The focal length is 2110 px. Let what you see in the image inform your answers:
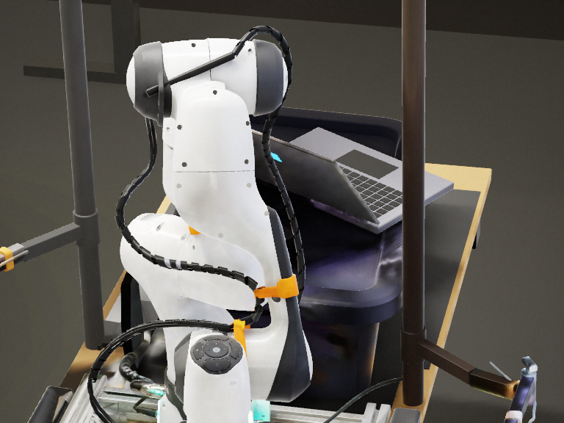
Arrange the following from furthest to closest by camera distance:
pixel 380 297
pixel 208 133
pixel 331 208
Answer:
pixel 331 208, pixel 380 297, pixel 208 133

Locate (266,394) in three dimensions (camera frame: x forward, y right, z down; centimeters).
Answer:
(280.9, -2.0, 24.4)

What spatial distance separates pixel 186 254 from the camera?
3.05 m

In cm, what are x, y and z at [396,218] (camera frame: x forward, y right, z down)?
(358.0, 19.4, 1.2)

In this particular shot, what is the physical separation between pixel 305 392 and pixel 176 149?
78.2cm

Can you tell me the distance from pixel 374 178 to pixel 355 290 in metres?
0.36

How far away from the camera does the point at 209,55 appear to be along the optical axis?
2857 millimetres

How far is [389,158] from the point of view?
3766 millimetres

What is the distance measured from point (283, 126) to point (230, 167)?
1118 millimetres

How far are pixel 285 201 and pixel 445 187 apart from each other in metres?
0.65

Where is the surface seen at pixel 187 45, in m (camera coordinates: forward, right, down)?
(2.865, -0.128, -0.225)

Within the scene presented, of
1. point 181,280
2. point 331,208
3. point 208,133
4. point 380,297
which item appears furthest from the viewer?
point 331,208

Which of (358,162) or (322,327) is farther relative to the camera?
(358,162)

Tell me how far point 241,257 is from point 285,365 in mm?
274

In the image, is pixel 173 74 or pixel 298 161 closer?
pixel 173 74

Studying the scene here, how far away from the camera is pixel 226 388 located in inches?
106.34

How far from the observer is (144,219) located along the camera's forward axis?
3114mm

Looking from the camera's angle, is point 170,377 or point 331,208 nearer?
point 170,377

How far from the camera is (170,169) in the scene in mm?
3004

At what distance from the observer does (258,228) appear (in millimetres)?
2790

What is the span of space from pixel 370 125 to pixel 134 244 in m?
1.02

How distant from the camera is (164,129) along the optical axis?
3.00 meters

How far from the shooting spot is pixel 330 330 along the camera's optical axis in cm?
337.7
